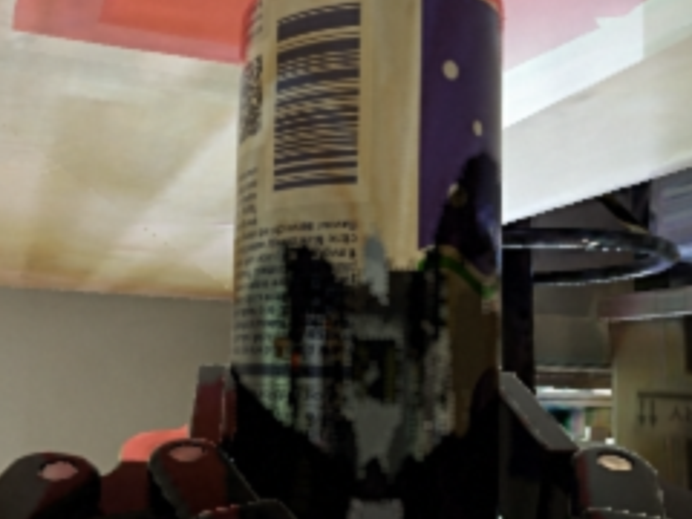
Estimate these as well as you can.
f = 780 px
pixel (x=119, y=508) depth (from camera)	11 centimeters
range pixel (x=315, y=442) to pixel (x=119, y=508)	4 centimeters
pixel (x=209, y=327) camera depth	100 centimeters
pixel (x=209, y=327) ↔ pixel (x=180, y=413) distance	12 centimeters
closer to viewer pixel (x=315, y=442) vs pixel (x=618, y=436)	Pixel (x=315, y=442)
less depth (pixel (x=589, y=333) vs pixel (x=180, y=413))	Pixel (x=180, y=413)
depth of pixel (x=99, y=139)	35 centimeters
